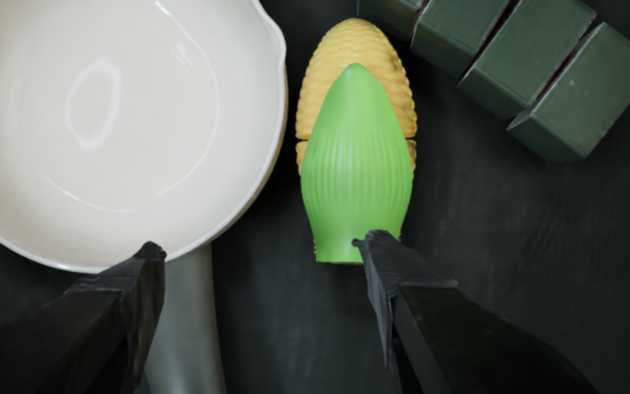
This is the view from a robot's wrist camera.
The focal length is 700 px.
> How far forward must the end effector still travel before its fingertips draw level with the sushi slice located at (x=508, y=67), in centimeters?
Approximately 6.8 cm.
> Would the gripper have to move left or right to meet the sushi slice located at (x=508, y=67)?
Right.
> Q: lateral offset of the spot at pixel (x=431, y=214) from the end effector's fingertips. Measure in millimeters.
Right by 54 mm.
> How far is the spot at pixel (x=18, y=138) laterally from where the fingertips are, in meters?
Left by 0.094 m.
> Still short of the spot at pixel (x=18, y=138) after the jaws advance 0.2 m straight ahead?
No.
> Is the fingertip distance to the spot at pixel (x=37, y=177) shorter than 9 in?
Yes.
